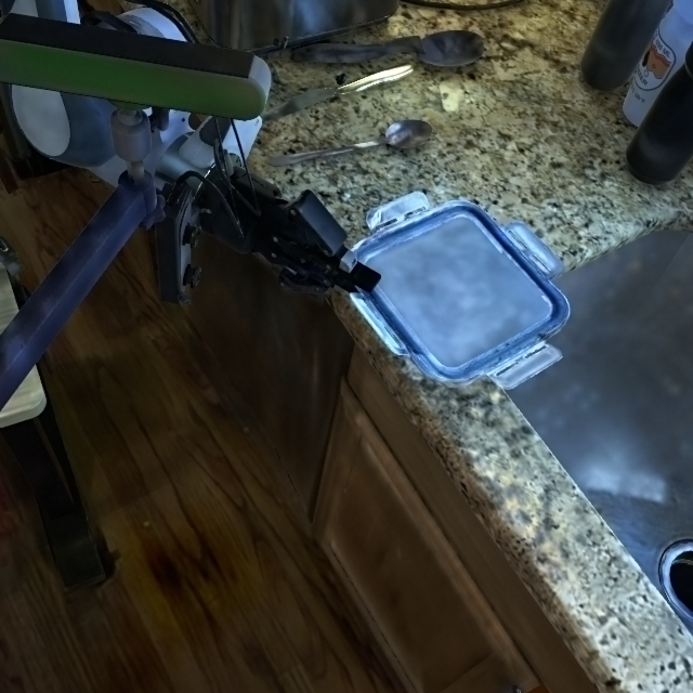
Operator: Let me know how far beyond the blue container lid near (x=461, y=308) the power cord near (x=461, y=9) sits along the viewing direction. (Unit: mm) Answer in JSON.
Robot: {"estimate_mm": 344}
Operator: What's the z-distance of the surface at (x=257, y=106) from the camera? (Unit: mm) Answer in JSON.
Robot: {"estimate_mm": 469}
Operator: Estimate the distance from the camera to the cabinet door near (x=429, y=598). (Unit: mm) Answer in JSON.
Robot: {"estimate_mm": 1036}
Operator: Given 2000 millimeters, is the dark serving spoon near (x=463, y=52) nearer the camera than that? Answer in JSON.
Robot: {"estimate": true}
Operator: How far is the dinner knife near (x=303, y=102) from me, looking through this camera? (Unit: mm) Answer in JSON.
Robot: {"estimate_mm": 946}
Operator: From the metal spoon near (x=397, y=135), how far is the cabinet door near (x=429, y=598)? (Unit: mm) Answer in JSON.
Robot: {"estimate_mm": 608}
